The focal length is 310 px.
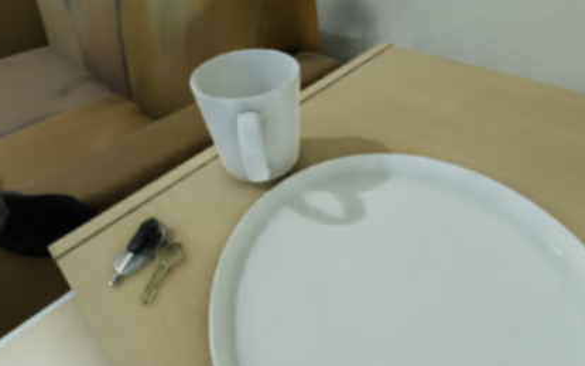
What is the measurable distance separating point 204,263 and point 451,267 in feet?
0.628

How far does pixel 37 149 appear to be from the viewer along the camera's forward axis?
2.778 ft

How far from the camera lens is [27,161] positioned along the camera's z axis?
80.9 cm

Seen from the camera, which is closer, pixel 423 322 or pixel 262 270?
pixel 423 322

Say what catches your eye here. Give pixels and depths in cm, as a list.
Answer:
- keys (142,245): 25.4 cm
- dark grey sock (30,229): 31.5 cm
- white mug (242,112): 23.6 cm

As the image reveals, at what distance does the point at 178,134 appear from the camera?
0.448 metres

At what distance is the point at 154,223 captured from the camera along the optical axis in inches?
10.46

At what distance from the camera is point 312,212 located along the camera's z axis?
270mm

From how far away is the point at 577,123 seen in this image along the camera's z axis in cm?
34.0

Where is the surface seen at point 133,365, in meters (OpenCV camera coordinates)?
(-0.105, 0.121, 0.199)

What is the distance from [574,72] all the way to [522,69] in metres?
0.076

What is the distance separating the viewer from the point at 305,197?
0.283 m

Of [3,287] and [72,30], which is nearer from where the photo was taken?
[3,287]

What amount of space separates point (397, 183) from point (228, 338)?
19.5cm

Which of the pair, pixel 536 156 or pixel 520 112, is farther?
pixel 520 112

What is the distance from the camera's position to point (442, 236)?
0.242m

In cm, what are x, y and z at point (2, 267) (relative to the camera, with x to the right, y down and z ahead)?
(-30.9, 9.1, 32.5)

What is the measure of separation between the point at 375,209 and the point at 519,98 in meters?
0.273
